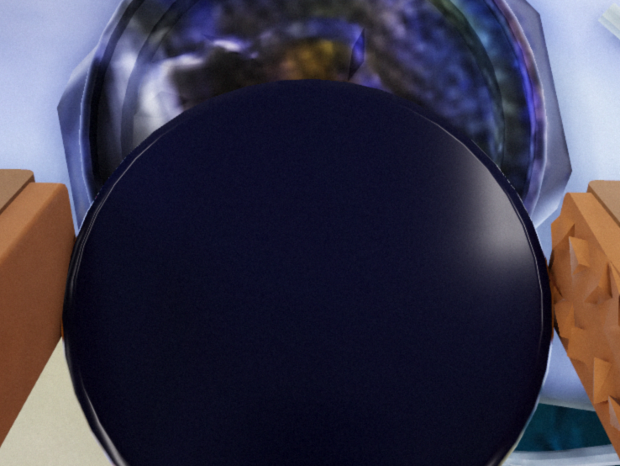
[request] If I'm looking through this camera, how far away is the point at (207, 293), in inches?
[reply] 2.4 inches
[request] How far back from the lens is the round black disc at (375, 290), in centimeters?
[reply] 6.2 centimeters
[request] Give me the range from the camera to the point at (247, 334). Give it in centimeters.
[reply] 6.0 centimeters
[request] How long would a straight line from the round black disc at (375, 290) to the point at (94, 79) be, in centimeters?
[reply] 3.6 centimeters
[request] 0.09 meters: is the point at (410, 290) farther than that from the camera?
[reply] no
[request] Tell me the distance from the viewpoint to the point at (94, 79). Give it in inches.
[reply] 2.8 inches
